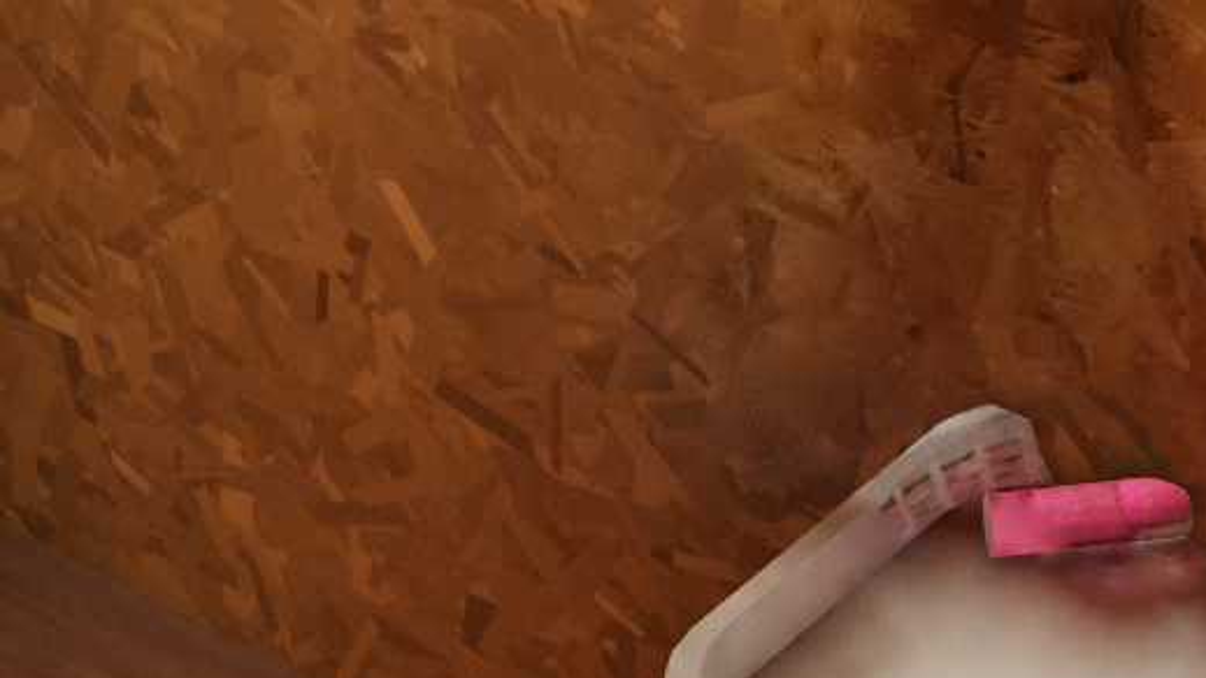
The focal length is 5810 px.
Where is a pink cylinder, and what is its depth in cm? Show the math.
Position in the image: (1163, 518)
Edges: (985, 526), (1191, 505)
Apparent span = √((1191 - 985)² + (526 - 505)²) = 207 px
True span ≈ 10.3 cm
Depth = focal length · true span / apparent span = 5810 · 10.3 / 207 = 289.1 cm
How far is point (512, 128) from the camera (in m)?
3.006
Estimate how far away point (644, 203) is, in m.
2.976
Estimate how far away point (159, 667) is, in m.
3.414
